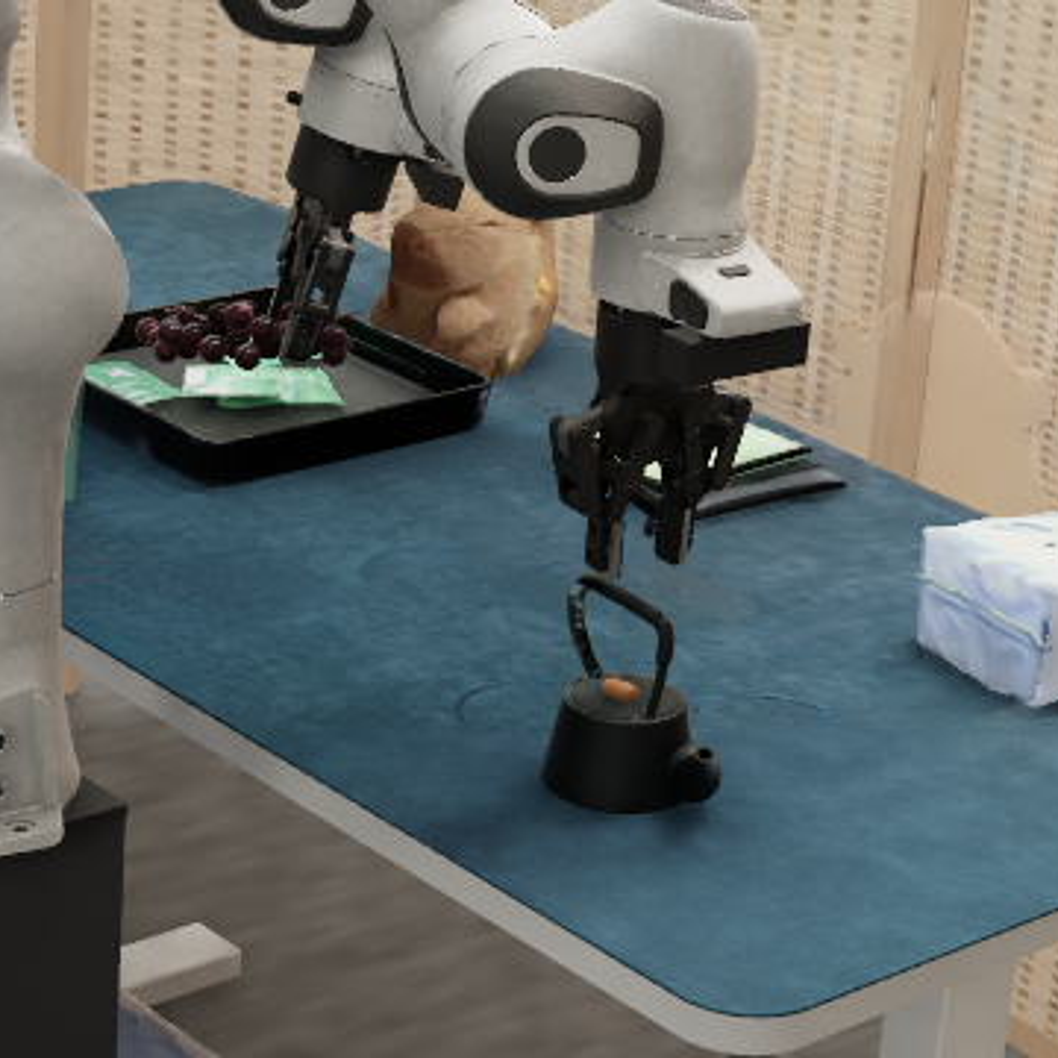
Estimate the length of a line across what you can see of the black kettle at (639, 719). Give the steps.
True size ≈ 12.4 cm
Edge pixels: (624, 813), (657, 608)
Size in pixels = √((657 − 624)² + (813 − 608)²) = 208 px
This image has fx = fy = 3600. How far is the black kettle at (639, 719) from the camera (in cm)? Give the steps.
Depth = focal length × true size / size in pixels = 3600 × 12.4 / 208 = 214.6 cm
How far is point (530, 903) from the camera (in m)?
2.021
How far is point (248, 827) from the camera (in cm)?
368.8
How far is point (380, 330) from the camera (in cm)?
280.6
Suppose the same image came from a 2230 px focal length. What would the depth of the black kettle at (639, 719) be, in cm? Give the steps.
Depth = focal length × true size / size in pixels = 2230 × 12.4 / 208 = 132.9 cm
